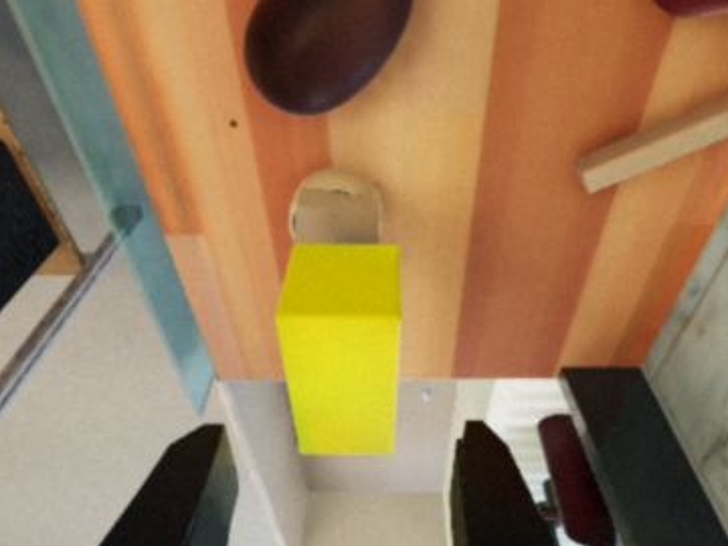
range the dark brown egg at (302, 31) to point (243, 522) (centimetres)	186.4
true distance the yellow block at (340, 300) to the pale wooden stick at (642, 154) (centimetres)	13.5
viewer distance to the yellow block at (340, 300) (centimetres)	11.1
range offset point (85, 326) behind the pale wooden stick at (642, 154) (centimetres)	89.3
the dark brown egg at (302, 31) distance from viewpoint (centimetres)	12.7
distance from camera to point (714, 49) (centimetres)	15.9
depth reading for point (551, 431) (centimetres)	29.3
